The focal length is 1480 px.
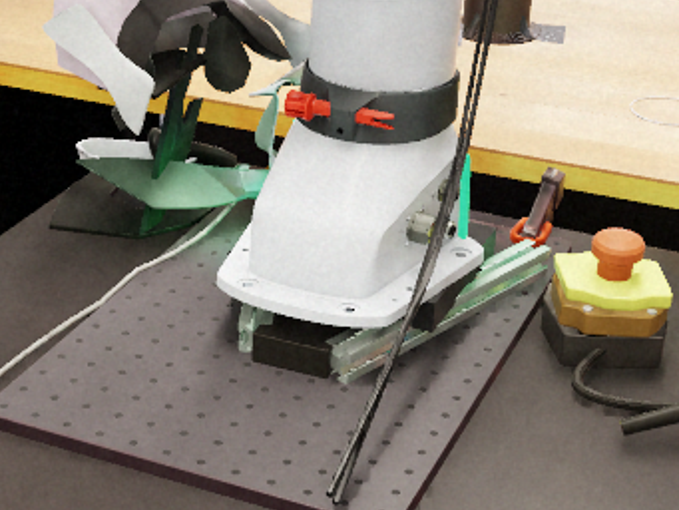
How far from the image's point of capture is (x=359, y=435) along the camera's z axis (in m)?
0.945

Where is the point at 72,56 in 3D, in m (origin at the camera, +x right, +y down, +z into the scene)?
(-0.219, -0.162, 1.217)

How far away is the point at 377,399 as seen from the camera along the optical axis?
0.974m

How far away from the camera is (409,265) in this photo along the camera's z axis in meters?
1.104

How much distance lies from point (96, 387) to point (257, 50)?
385mm

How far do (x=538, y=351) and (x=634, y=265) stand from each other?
9.8cm

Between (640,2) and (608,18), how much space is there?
0.089 m

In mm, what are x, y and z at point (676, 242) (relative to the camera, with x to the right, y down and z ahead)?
(531, -20, 2368)

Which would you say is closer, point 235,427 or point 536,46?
point 235,427

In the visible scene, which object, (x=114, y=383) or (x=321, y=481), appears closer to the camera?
(x=321, y=481)

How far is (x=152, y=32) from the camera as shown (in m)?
1.207

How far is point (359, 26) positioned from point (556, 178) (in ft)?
1.128

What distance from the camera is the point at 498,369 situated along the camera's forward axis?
1112 millimetres

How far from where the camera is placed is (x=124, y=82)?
1.166 meters

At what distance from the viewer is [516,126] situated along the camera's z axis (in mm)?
1525

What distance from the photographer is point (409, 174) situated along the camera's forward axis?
1080mm

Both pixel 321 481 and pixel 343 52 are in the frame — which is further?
pixel 343 52

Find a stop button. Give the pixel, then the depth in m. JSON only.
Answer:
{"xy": [620, 291], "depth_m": 1.113}
